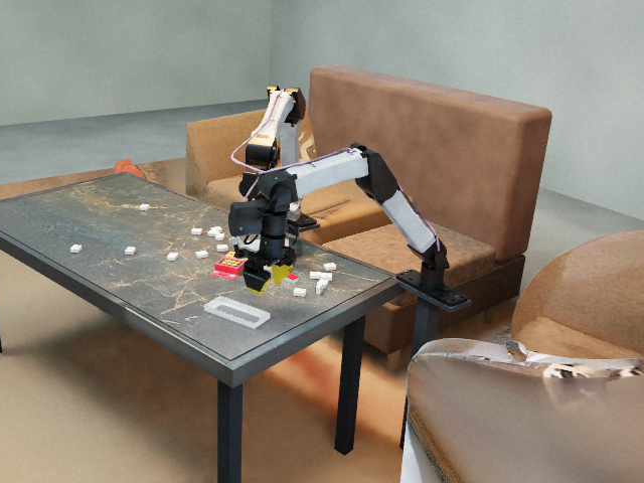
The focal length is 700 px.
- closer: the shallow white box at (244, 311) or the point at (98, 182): the shallow white box at (244, 311)
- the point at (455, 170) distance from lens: 2.61 metres
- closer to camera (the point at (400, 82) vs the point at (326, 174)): the point at (326, 174)
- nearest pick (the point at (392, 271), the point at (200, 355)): the point at (200, 355)
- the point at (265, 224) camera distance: 1.54 metres
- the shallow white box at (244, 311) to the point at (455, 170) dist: 1.24 metres
